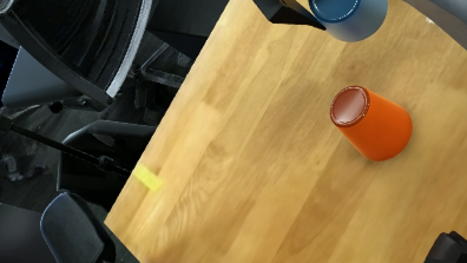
Ignore everything else; how wide is the orange cup @ column 368, row 118, in mm?
Answer:
roughly 67 mm
Guess the length of the orange cup @ column 368, row 118. Answer in mm.
Answer:
roughly 104 mm
